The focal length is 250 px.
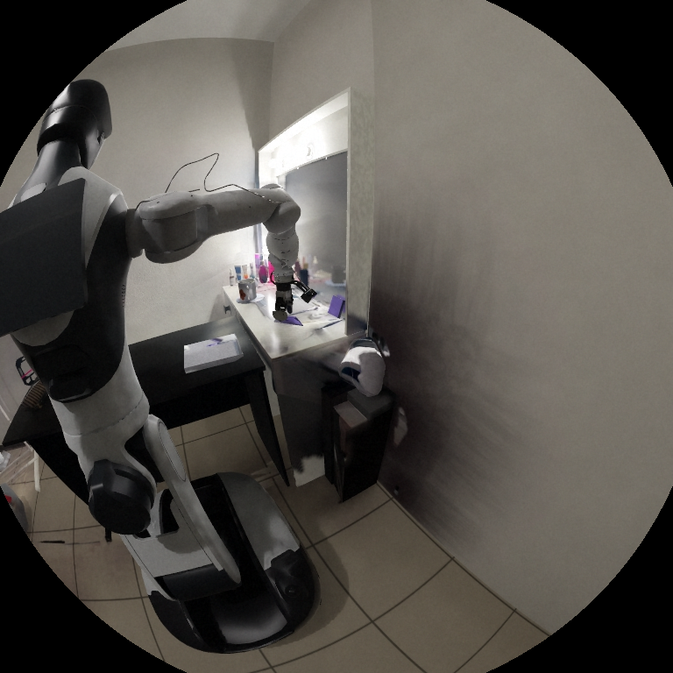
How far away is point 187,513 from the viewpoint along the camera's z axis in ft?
1.316

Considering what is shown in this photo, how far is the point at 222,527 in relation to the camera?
2.251 feet

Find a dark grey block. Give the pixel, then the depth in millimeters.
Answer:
(370,405), 835 millimeters

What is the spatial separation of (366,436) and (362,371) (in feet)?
0.867

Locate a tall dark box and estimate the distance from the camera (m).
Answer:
[350,444], 0.848 m

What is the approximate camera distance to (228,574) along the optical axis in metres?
0.382

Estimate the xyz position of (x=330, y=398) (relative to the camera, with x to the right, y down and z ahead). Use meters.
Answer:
(-0.020, 0.215, 0.867)

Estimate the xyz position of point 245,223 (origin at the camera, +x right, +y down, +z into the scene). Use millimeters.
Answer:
(-196, -245, 486)

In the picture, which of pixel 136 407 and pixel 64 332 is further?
pixel 136 407

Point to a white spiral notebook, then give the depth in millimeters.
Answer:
[206, 349], 807 millimeters

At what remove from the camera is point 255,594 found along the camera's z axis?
1.632 ft

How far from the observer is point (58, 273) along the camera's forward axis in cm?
16.4

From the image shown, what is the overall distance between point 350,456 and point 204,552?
622 mm

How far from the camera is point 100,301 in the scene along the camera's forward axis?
0.277m

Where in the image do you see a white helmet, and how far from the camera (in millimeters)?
(368, 369), 823 millimeters

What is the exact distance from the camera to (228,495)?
2.453 feet

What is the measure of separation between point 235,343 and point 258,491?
560 mm

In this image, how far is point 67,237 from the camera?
164 mm

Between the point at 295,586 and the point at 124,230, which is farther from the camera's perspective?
the point at 295,586

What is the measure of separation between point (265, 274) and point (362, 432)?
3.548 feet

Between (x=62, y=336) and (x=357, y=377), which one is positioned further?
(x=357, y=377)
